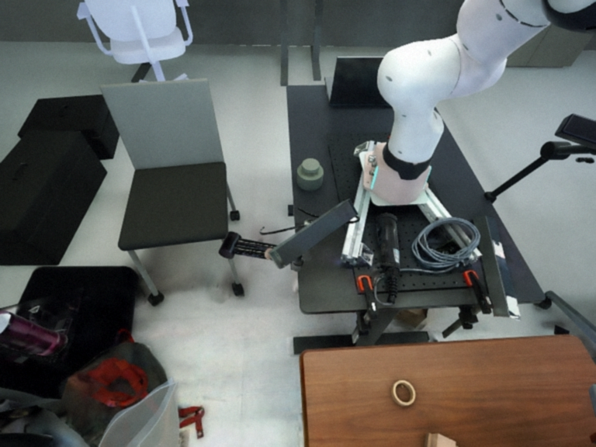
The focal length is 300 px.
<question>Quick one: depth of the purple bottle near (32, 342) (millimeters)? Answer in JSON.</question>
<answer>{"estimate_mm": 780}</answer>
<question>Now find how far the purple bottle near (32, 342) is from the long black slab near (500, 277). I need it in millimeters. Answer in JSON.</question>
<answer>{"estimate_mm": 1214}</answer>
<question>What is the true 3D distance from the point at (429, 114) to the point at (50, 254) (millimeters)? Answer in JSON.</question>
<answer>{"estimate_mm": 1768}</answer>
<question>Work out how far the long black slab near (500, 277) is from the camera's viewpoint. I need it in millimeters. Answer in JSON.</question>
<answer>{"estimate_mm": 732}</answer>
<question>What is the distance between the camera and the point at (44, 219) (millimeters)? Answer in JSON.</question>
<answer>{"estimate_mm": 1439}</answer>
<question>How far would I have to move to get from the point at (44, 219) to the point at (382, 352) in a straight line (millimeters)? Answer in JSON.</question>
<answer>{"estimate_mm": 1655}</answer>
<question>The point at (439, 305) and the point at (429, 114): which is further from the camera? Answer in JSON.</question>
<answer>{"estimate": "point at (439, 305)"}</answer>
